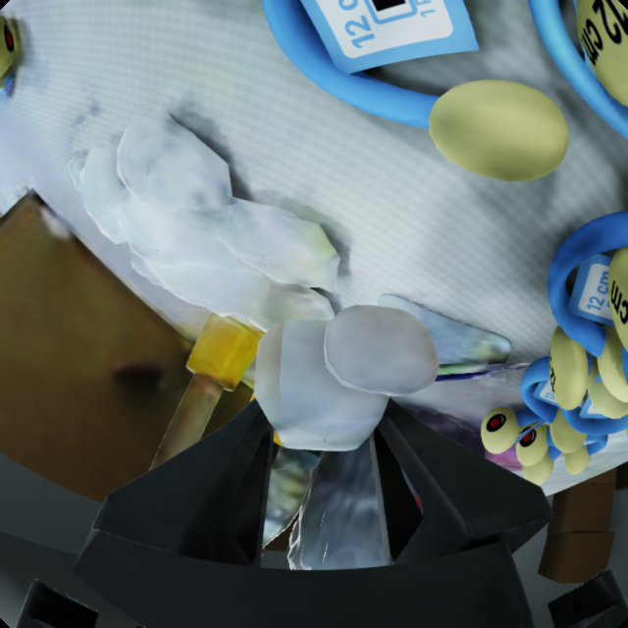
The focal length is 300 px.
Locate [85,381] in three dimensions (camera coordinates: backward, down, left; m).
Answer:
(-0.297, 0.085, 0.288)

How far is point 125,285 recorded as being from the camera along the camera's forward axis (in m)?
0.34

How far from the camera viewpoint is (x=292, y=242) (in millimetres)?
147

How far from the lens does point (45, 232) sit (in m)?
0.25

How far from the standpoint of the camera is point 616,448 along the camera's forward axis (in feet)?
0.75

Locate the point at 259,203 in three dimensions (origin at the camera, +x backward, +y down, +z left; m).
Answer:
(-0.158, -0.061, 0.030)

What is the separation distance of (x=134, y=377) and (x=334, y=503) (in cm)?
29.9

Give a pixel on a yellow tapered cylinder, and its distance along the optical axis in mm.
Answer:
(221,355), 279 mm

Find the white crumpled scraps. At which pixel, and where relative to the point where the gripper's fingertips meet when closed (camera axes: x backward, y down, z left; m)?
(196, 216), offset (-0.031, -0.084, 0.064)

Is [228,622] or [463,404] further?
[463,404]

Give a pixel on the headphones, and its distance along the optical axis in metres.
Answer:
[332,53], 0.070 metres

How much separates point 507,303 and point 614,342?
69mm

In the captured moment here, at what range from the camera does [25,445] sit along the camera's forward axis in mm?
217

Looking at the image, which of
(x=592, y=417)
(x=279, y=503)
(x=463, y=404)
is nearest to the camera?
(x=592, y=417)

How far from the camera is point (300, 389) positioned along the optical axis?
71 mm

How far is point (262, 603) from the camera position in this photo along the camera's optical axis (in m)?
0.03

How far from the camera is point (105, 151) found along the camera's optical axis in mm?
130

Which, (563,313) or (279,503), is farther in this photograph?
(279,503)

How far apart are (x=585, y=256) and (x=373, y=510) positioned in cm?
27.9

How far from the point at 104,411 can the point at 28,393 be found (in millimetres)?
107
